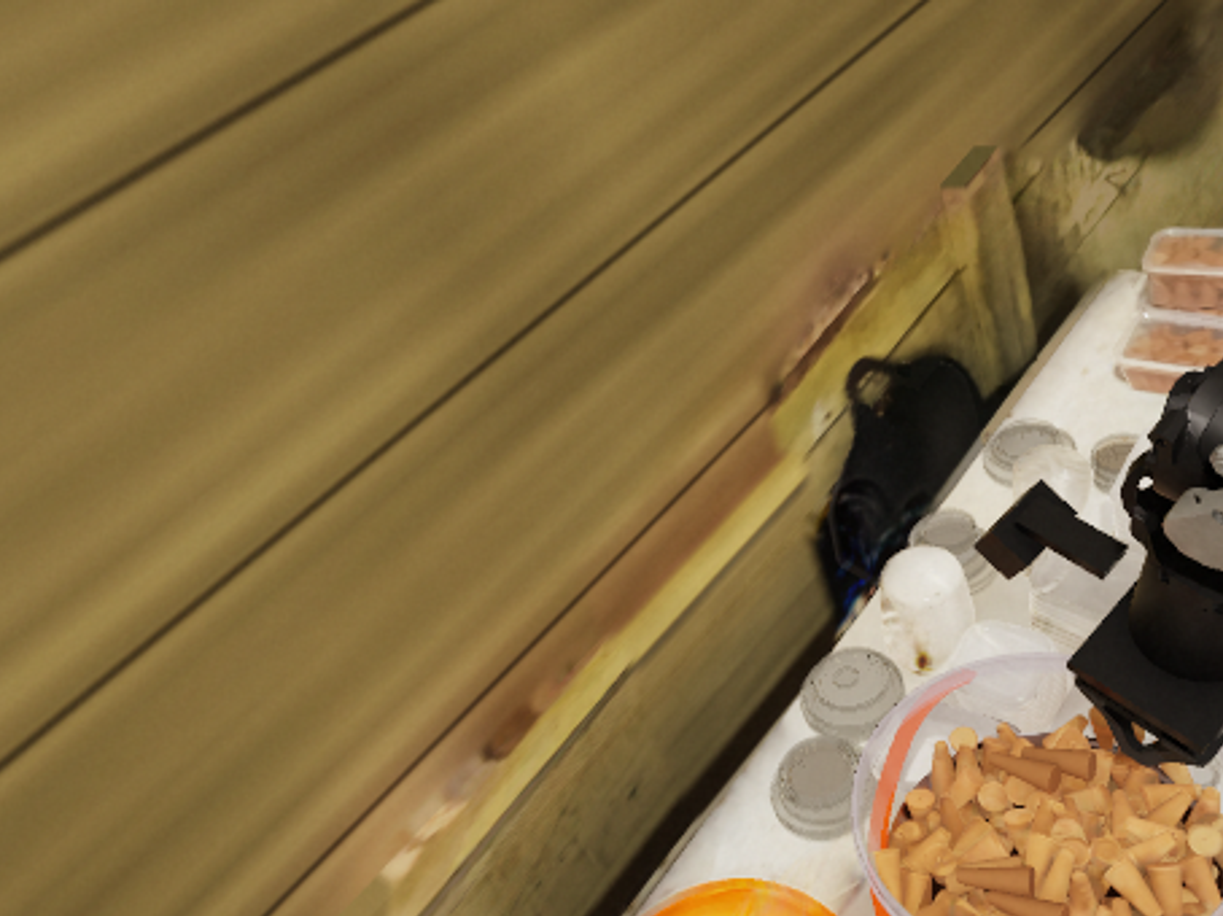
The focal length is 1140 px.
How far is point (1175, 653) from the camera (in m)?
0.491
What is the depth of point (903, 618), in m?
0.876
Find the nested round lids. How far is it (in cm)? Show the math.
Position in the image: (804, 774)
Edges: (786, 788), (853, 754)
Size in pixels = √((853 − 786)² + (788 − 754)²) = 75 px
Real size ≈ 5.4 cm
Depth = focal length × real size ÷ size in pixels = 1140 × 5.4 ÷ 75 = 82.1 cm
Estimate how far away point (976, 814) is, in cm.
68.1
